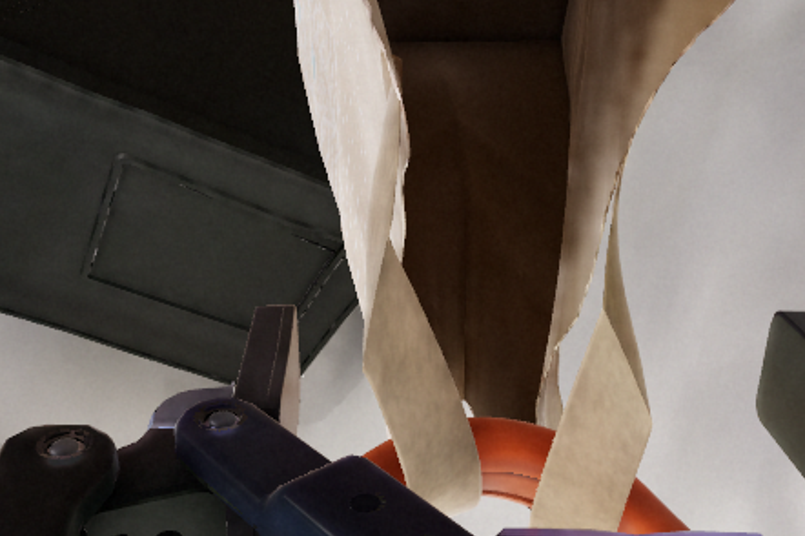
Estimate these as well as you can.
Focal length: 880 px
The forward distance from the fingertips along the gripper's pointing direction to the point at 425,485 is 0.7 centimeters.
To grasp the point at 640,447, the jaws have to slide right.
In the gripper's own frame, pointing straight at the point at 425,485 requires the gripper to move down.
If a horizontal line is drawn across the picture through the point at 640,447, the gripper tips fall above it.
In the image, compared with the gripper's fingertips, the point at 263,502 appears lower.
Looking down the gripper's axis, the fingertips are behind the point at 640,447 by 1.2 centimeters.
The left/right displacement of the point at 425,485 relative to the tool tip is 1.6 centimeters left.
